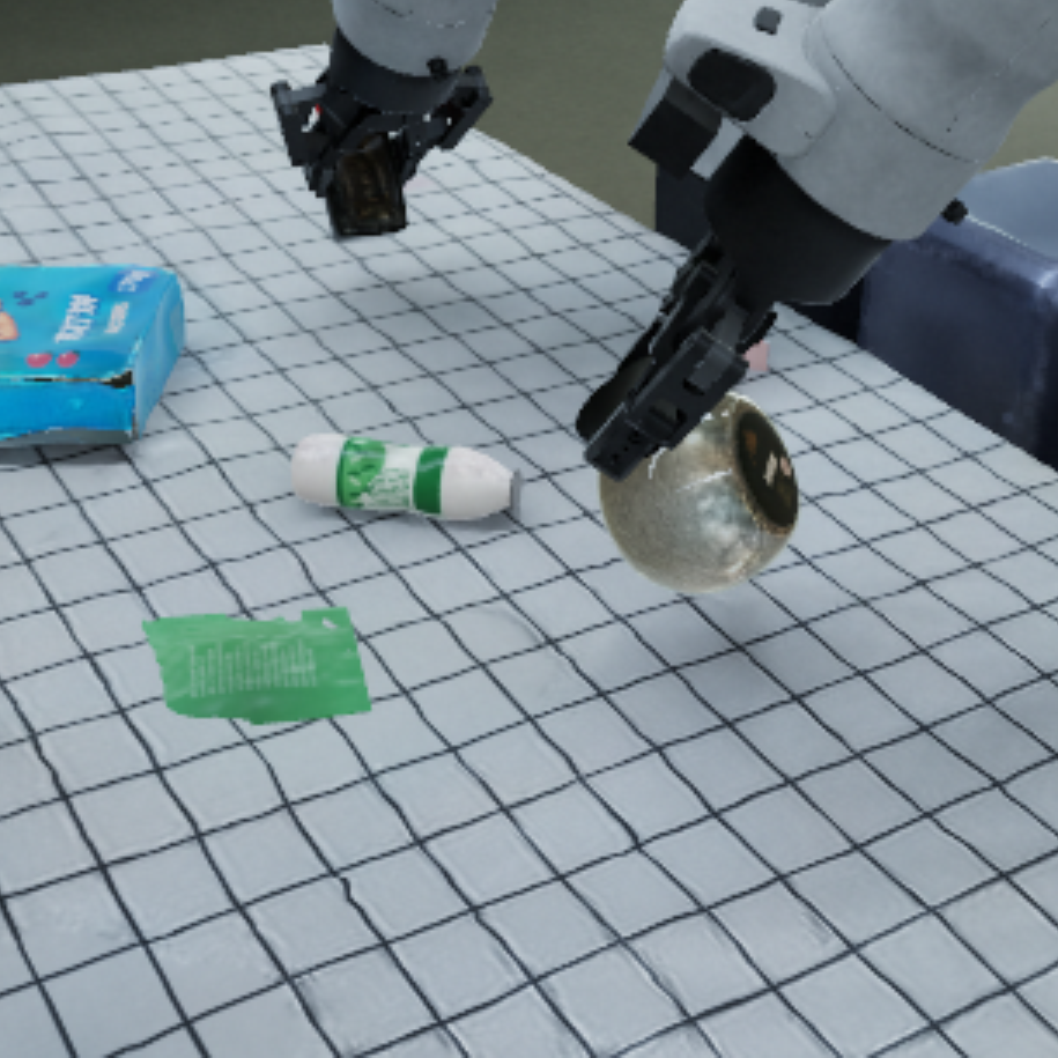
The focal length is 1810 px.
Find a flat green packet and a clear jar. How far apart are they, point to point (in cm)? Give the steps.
Flat green packet: pixel (251, 657), depth ≈ 82.9 cm
Clear jar: pixel (719, 542), depth ≈ 79.6 cm
Offset across the image ≈ 22.3 cm
Depth offset = 82.9 - 79.6 = 3.3 cm
Total distance = sqrt(offset across the image^2 + depth offset^2) = sqrt(22.3^2 + 3.3^2) = 22.5 cm
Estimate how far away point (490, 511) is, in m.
0.95
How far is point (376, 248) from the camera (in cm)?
127.4
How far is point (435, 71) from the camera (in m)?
1.01
